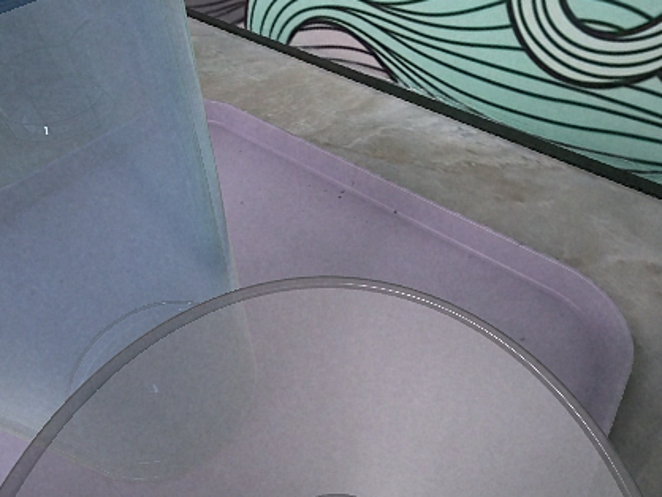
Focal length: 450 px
* **the surface at 558,111/the surface at 331,24 closer to camera:** the surface at 558,111
* **camera depth of the surface at 284,192:** 0.231 m
* **sensor-to-surface at 303,231 distance:** 0.213 m
